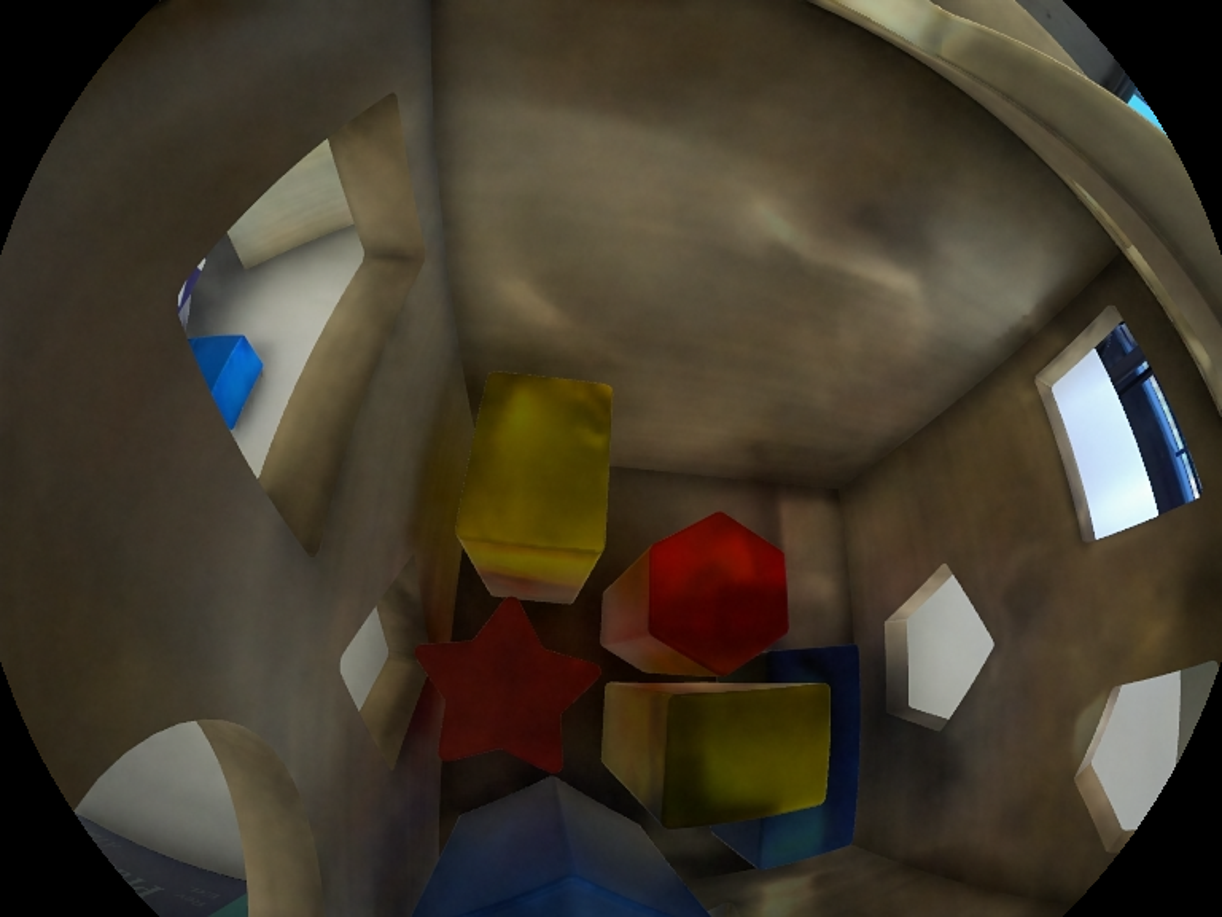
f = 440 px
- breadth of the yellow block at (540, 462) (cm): 2
